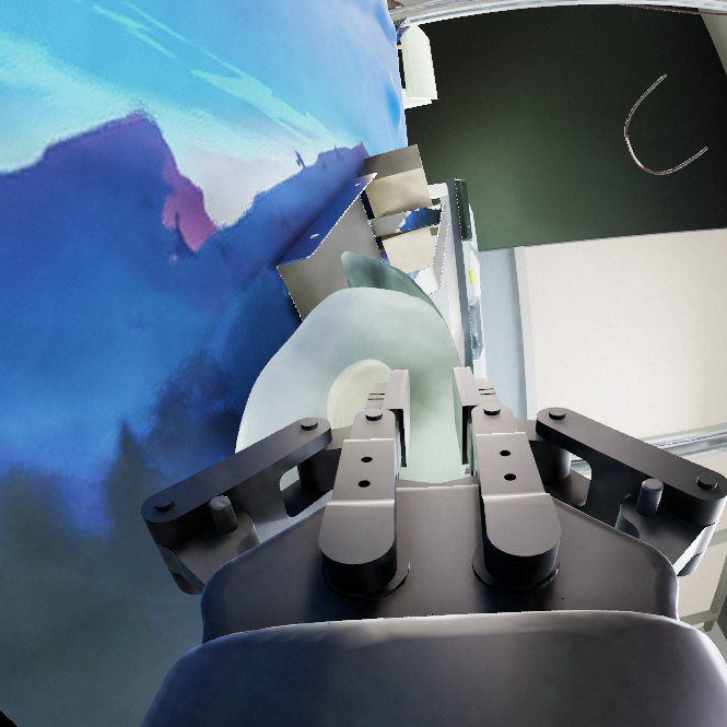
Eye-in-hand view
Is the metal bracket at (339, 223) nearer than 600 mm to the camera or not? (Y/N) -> Y
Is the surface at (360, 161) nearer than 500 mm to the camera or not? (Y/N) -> Y
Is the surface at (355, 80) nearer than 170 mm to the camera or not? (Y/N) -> N
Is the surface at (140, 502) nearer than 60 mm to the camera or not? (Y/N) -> N
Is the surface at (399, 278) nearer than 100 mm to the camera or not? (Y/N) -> N
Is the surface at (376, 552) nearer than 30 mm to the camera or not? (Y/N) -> N
